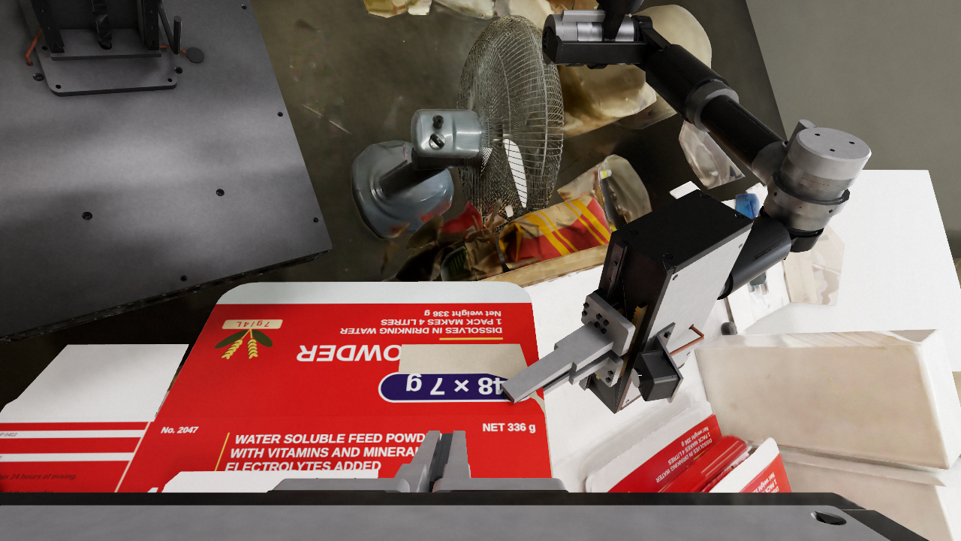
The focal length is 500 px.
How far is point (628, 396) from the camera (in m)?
0.374
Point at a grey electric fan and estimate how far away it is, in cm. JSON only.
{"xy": [392, 179], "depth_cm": 133.3}
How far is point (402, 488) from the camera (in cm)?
9.7
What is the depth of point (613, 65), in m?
1.476
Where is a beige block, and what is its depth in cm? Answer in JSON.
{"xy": [874, 378], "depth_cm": 53.0}
